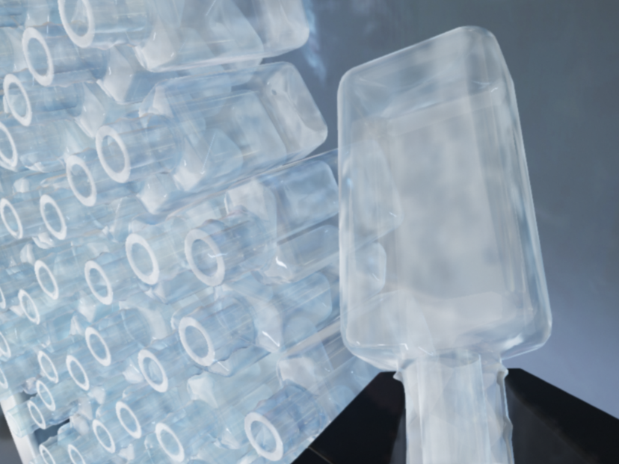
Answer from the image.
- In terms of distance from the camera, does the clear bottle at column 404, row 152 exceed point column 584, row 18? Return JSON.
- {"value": false}
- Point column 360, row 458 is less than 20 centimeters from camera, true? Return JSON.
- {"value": true}
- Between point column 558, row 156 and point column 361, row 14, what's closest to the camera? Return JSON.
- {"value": "point column 558, row 156"}
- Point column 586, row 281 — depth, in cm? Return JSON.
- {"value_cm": 18.6}
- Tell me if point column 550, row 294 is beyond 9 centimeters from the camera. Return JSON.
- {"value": true}
